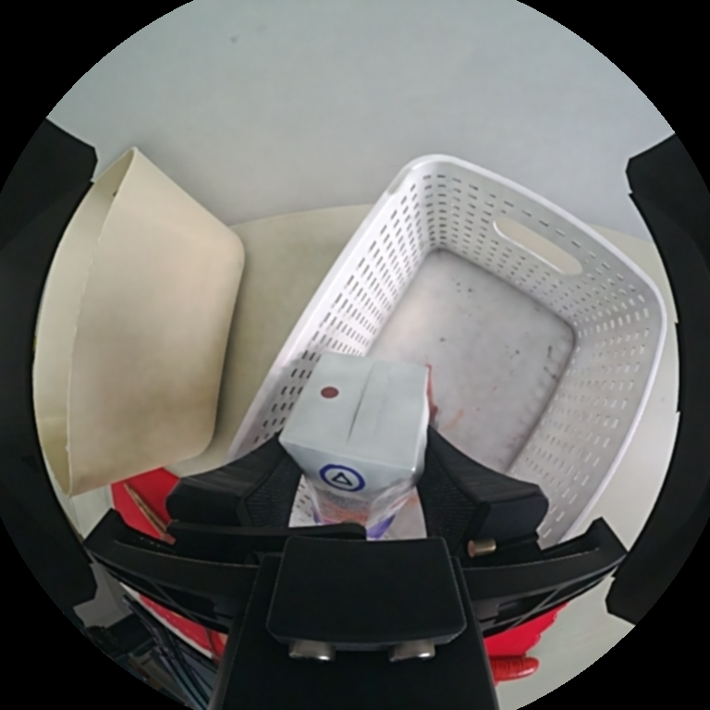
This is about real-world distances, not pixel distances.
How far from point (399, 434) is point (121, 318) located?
0.154 metres

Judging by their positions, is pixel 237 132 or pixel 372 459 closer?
pixel 372 459

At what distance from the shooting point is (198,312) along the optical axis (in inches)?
6.87

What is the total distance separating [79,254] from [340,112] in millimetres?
283

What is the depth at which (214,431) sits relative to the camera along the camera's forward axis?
219 millimetres

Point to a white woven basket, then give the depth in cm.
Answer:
[518,361], 15.9 cm

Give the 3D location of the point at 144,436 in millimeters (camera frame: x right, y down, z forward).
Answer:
(-139, 54, 134)

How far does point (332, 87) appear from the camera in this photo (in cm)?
9.0

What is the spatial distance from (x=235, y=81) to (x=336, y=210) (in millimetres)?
140

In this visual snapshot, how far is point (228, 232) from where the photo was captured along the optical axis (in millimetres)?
202

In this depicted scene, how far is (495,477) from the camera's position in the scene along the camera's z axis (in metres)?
0.066

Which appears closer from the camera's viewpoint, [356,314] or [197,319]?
[356,314]

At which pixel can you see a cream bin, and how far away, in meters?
(140, 344), 0.126 meters

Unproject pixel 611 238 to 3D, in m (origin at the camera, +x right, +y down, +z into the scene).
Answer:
(0.225, -0.102, 0.142)

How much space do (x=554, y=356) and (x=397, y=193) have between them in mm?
148

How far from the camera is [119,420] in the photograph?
113 mm

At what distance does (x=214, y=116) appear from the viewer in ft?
0.331

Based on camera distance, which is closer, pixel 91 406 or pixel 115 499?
pixel 91 406

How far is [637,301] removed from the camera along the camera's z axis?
0.258ft
